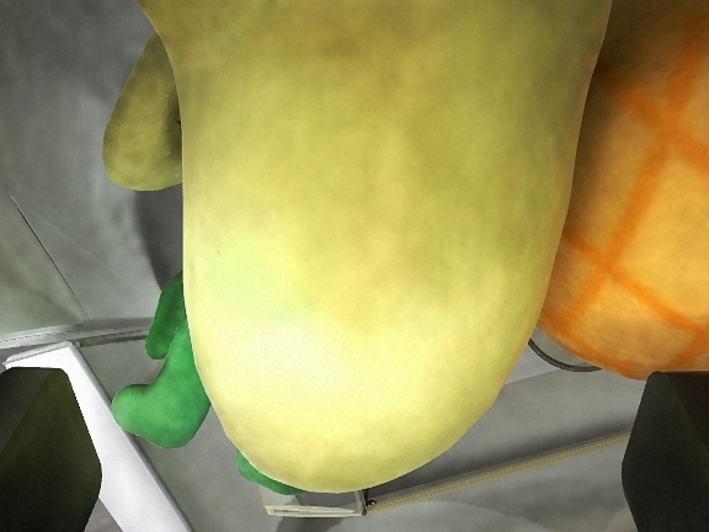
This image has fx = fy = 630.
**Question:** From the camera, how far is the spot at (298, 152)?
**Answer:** 2.6 in.

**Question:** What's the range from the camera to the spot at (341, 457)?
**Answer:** 3.3 in.

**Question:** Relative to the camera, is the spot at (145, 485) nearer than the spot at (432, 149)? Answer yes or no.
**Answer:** No.

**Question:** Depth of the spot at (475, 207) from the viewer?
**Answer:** 2.7 in.

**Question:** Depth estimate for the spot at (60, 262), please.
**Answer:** 5.9 in.

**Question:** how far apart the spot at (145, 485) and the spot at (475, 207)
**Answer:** 4.2 in.

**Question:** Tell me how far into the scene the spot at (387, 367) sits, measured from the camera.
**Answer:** 2.9 in.

